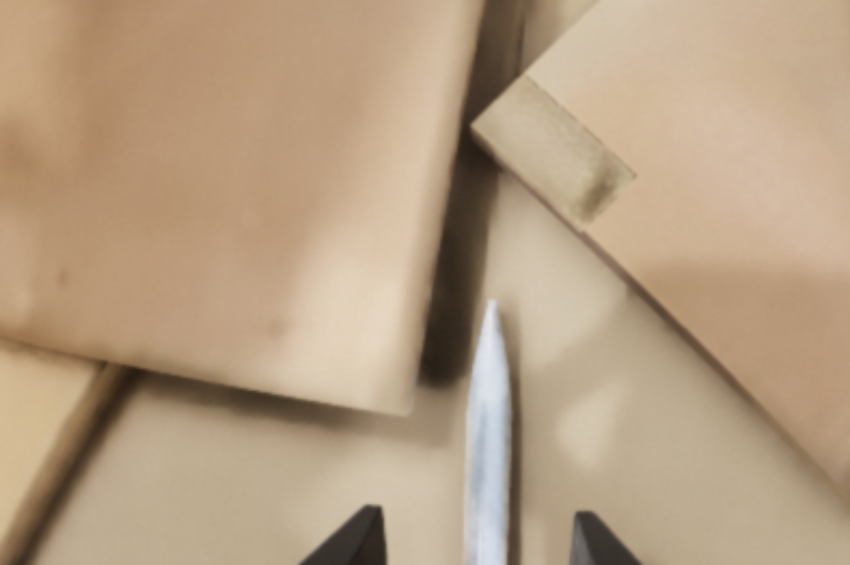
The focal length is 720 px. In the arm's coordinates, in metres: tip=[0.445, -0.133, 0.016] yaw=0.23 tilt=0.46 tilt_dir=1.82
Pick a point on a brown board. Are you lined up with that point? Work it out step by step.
Brown board: at (307, 104)
Spot straight below the gripper: (481, 504)
Gap right in the image ~ -0.036 m
Gap up in the image ~ 0.076 m
Image right, in the arm's axes = (cos(yaw), sin(yaw)) = (cos(0.23), sin(0.23)) = (0.974, 0.228)
Image up, in the arm's axes = (-sin(yaw), cos(yaw)) = (-0.228, 0.974)
Move = gap right * image right + gap up * image up = -0.036 * (0.974, 0.228) + 0.076 * (-0.228, 0.974) = (-0.052, 0.066) m
New position = tip + move = (0.445, -0.133) + (-0.052, 0.066) = (0.393, -0.067) m
Distance to move = sqrt((-0.052)**2 + 0.066**2) = 0.084 m
Lined up (within 0.02 m)? 0.084 >= 0.02, so no
